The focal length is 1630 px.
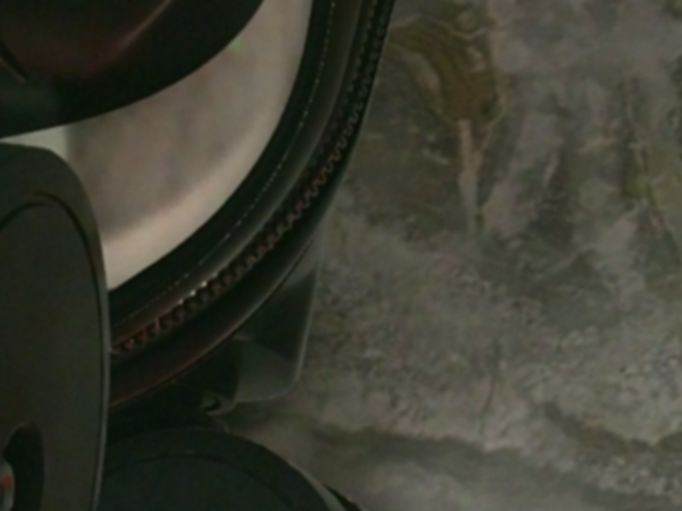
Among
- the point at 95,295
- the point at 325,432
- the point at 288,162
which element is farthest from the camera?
the point at 325,432

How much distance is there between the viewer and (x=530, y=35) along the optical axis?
0.312m

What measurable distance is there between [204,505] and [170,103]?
3.43 inches

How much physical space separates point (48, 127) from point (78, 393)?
0.030 meters

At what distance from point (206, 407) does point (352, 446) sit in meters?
0.029

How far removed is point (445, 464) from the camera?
28.7 cm

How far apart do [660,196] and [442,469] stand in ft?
0.215

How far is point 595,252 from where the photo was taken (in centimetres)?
29.8

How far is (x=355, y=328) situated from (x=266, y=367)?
3.8 cm

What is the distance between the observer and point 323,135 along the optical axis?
7.58 inches

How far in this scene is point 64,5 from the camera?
141mm

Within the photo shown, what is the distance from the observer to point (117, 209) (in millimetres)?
169

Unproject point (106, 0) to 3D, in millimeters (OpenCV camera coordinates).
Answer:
(-20, -21, 140)

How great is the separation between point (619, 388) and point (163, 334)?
0.386ft

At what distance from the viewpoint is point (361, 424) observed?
290 mm

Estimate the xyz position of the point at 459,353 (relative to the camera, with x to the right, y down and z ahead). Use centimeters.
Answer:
(2.1, 1.8, 29.3)

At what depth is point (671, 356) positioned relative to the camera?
291mm

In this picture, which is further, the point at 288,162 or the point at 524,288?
the point at 524,288

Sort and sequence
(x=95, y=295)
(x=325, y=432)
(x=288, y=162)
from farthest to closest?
(x=325, y=432) → (x=288, y=162) → (x=95, y=295)

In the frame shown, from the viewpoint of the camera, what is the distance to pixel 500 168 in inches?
11.97

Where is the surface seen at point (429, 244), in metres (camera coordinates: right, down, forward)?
(0.016, -0.002, 0.300)
